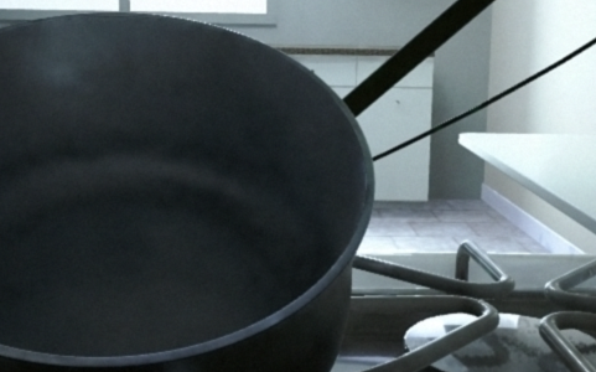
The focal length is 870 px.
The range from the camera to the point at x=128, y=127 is 37.6 centimeters.
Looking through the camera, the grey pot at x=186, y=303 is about 34.0 centimeters away.
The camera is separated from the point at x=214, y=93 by 35.5 centimeters.
